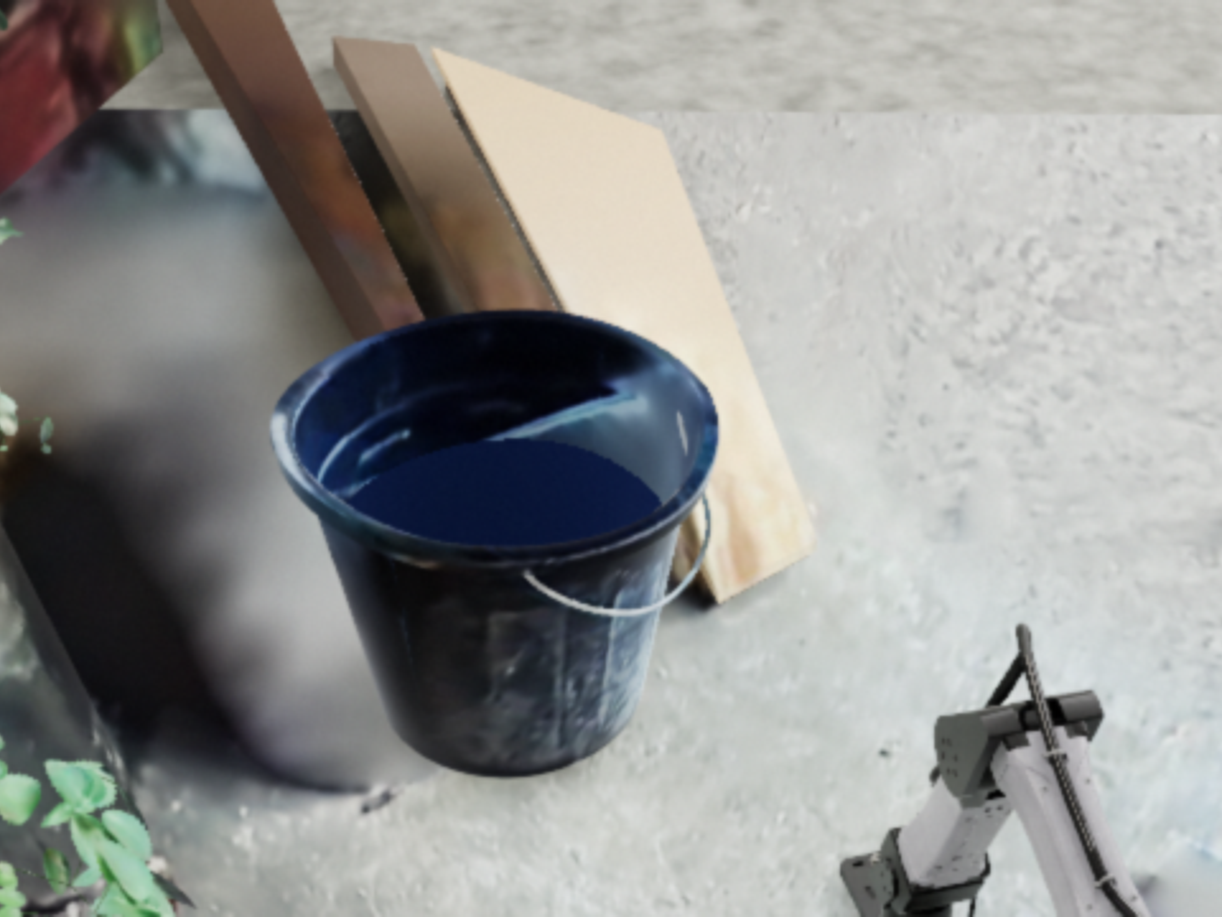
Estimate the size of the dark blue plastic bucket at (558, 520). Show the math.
True size ≈ 44.2 cm
Opposite edges: (446, 316), (623, 730)
Size in the image = √((623 − 446)² + (730 − 316)²) = 450 px
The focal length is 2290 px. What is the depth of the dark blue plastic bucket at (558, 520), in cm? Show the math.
Depth = focal length × true size / size in the image = 2290 × 44.2 / 450 = 224.9 cm
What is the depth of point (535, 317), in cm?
226.1
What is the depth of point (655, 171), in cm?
306.8
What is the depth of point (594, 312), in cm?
280.1
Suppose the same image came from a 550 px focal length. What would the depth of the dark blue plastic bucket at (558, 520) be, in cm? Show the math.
Depth = focal length × true size / size in the image = 550 × 44.2 / 450 = 54.0 cm
